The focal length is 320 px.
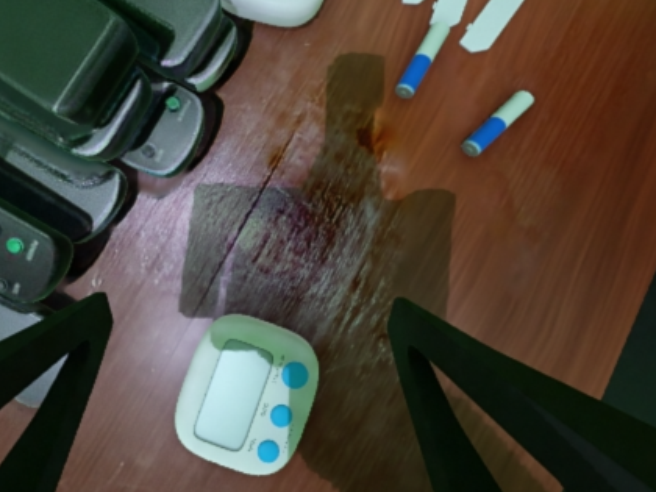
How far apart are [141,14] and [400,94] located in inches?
5.58

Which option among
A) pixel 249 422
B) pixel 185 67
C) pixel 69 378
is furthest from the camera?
pixel 249 422

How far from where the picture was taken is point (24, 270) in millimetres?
120

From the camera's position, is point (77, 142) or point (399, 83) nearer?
point (77, 142)

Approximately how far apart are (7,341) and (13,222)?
0.097 metres

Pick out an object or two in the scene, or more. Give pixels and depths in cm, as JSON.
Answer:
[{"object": "white timer", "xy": [261, 374], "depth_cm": 16.5}]

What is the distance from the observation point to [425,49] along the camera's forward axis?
189mm

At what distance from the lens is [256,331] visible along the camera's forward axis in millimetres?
163

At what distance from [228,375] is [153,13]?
17.8cm

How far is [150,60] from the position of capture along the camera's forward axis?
127 millimetres

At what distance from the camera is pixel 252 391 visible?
16.4cm

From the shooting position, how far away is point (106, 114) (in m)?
0.118

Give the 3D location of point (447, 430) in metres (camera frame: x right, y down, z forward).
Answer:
(0.027, 0.047, 0.096)

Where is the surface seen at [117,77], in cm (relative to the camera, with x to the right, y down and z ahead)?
(-8.9, -7.0, 11.2)

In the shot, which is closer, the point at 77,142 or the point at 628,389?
the point at 77,142

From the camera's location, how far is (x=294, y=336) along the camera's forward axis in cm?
17.3

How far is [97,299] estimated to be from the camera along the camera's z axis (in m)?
0.084

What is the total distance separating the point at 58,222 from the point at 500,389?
0.186 meters
